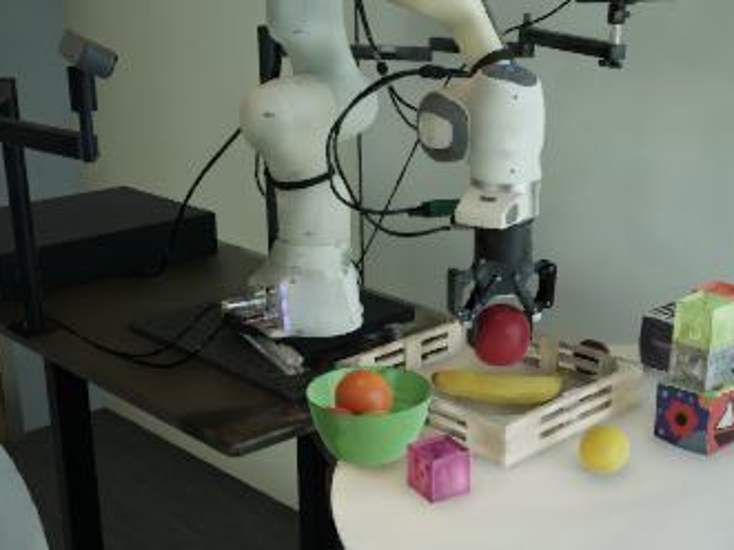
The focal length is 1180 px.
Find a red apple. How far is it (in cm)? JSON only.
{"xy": [511, 347], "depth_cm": 151.0}
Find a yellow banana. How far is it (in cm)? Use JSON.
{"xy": [533, 384], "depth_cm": 156.4}
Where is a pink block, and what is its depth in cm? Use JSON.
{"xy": [440, 457], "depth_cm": 132.7}
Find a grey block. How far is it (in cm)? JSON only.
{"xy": [695, 371], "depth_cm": 142.8}
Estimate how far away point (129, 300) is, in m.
2.155
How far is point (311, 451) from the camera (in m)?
1.887
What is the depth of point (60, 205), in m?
2.480
